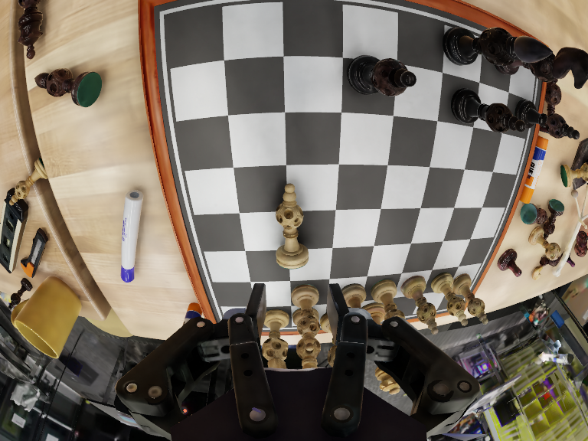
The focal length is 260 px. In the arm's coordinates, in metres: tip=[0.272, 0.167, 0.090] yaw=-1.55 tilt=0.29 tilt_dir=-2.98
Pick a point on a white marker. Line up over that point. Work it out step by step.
White marker: at (129, 206)
Where the gripper would land: (293, 248)
Gap right in the image ≈ -0.146 m
Gap up in the image ≈ 0.032 m
Image right, in the arm's axes = (cos(yaw), sin(yaw)) = (cos(-1.55), sin(-1.55)) = (0.021, -1.000)
Image up, in the arm's axes = (-sin(yaw), cos(yaw)) = (1.000, 0.021)
Move = gap right × image right + gap up × image up = -0.146 × (0.021, -1.000) + 0.032 × (1.000, 0.021) = (0.029, 0.147) m
New position = tip + move = (0.272, 0.167) + (0.029, 0.147) = (0.301, 0.314) m
Length of the move = √(0.029² + 0.147²) = 0.150 m
Already lined up (within 0.02 m)? 0.150 ≥ 0.02, so no
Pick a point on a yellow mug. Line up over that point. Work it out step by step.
Yellow mug: at (38, 318)
Where the gripper would land: (293, 248)
Gap right in the image ≈ -0.347 m
Gap up in the image ≈ -0.095 m
Image right, in the arm's axes = (cos(yaw), sin(yaw)) = (cos(-1.55), sin(-1.55)) = (0.021, -1.000)
Image up, in the arm's axes = (-sin(yaw), cos(yaw)) = (1.000, 0.021)
Move = gap right × image right + gap up × image up = -0.347 × (0.021, -1.000) + (-0.095) × (1.000, 0.021) = (-0.102, 0.345) m
New position = tip + move = (0.272, 0.167) + (-0.102, 0.345) = (0.170, 0.512) m
Length of the move = √((-0.102)² + 0.345²) = 0.360 m
Already lined up (within 0.02 m)? 0.360 ≥ 0.02, so no
